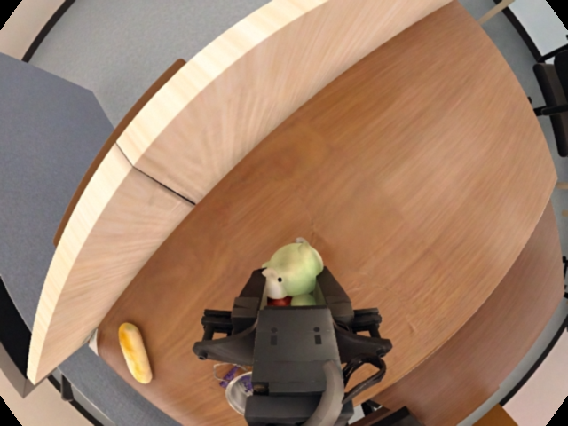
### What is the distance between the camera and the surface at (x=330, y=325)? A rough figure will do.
7 centimeters

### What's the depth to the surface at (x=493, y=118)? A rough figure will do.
20 centimeters

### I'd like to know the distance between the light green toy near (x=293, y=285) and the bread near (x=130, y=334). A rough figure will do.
23 centimeters

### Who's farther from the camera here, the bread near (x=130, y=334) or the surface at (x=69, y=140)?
the surface at (x=69, y=140)

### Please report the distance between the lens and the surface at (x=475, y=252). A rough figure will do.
22 centimeters

